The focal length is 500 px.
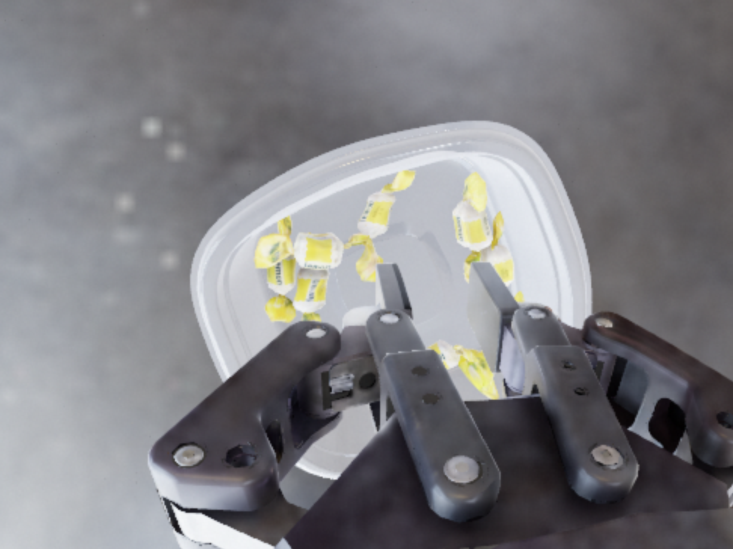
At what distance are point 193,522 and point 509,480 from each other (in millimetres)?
56

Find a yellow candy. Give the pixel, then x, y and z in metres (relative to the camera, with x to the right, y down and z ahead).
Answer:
(474, 213), at (0.052, -0.030, 0.237)

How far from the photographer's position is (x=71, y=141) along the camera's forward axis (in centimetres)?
22.6

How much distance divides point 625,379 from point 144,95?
0.235 metres

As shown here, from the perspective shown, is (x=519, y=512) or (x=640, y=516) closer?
(x=640, y=516)

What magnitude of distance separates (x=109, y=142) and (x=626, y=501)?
0.258m

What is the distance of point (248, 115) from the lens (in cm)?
23.0

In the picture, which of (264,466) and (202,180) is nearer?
(264,466)

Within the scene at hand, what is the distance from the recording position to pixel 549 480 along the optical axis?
3.02 inches

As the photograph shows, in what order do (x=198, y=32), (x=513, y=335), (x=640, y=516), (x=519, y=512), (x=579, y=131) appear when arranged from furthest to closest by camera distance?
(x=579, y=131) → (x=198, y=32) → (x=513, y=335) → (x=519, y=512) → (x=640, y=516)

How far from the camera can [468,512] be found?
0.068 metres

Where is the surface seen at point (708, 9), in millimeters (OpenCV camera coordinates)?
(192, -151, 211)

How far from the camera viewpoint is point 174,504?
0.079 metres

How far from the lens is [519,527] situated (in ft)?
0.224

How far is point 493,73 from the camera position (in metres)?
0.227

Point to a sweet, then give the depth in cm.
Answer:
[320,252], 23.8 cm

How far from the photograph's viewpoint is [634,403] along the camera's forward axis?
0.121 metres

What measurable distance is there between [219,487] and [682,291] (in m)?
0.307

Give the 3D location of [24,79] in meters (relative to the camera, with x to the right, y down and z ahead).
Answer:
(-0.177, -0.108, 0.210)
